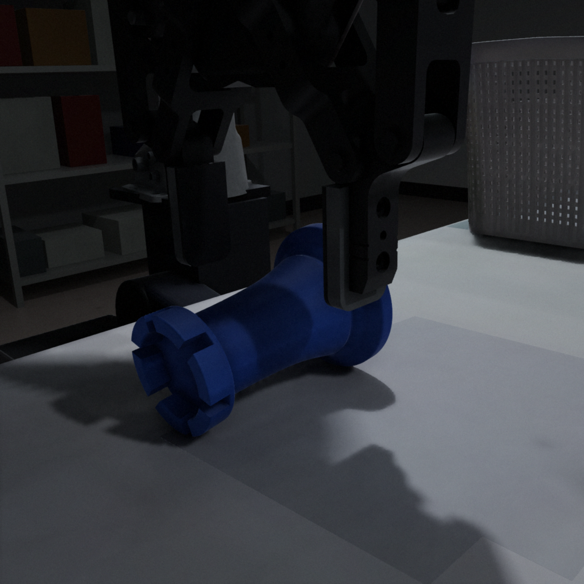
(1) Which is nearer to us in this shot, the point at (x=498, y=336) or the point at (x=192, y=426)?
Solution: Measured from the camera, the closer of the point at (x=498, y=336) and the point at (x=192, y=426) is the point at (x=192, y=426).
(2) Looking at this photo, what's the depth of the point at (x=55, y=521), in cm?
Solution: The range from the camera to the point at (x=55, y=521) is 17.7 centimetres.
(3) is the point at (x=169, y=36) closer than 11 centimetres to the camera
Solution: No.
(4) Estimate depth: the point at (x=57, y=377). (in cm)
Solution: In camera coordinates, the point at (x=57, y=377) has a depth of 26.6 centimetres.
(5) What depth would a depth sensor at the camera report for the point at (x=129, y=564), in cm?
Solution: From the viewpoint of this photo, the point at (x=129, y=564) is 16.0 centimetres away.
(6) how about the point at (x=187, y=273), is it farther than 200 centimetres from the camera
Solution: No.
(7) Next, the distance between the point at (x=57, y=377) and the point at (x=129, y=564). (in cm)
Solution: The real-world distance between the point at (x=57, y=377) and the point at (x=129, y=564) is approximately 12.3 centimetres.
